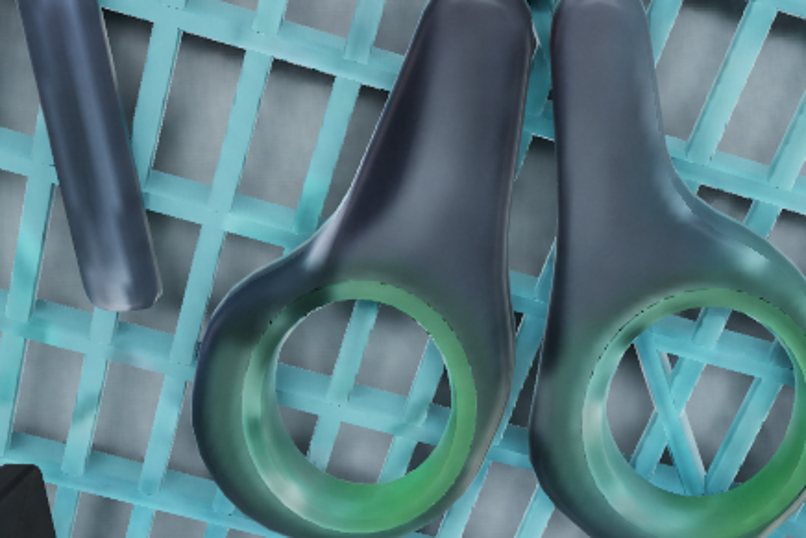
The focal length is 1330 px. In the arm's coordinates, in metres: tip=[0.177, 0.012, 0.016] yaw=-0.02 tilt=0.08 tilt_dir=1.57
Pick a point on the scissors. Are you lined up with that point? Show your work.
Scissors: pixel (424, 200)
Where the gripper would land: (510, 383)
Gap right in the image ≈ -0.008 m
Gap up in the image ≈ 0.024 m
Image right, in the arm's axes = (cos(yaw), sin(yaw)) = (cos(-0.02), sin(-0.02)) = (1.000, -0.020)
Image up, in the arm's axes = (-sin(yaw), cos(yaw)) = (0.020, 1.000)
Move = gap right × image right + gap up × image up = -0.008 × (1.000, -0.020) + 0.024 × (0.020, 1.000) = (-0.008, 0.024) m
Goal = tip + move = (0.177, 0.012) + (-0.008, 0.024) = (0.169, 0.036) m
Length of the move = √((-0.008)² + 0.024²) = 0.025 m
Lined up (within 0.02 m)? 0.025 ≥ 0.02, so no
